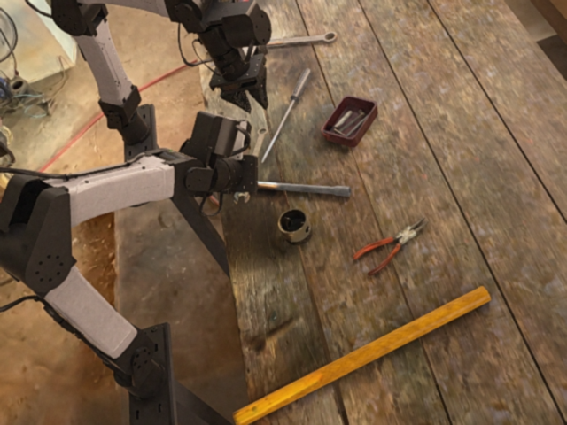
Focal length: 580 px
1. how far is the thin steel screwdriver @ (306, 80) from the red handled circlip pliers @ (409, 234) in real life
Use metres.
0.477 metres.
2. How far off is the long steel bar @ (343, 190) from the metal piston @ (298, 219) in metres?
0.101 metres.
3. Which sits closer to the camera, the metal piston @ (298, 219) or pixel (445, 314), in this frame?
Pixel (445, 314).
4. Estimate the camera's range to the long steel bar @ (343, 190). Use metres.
1.103 metres.
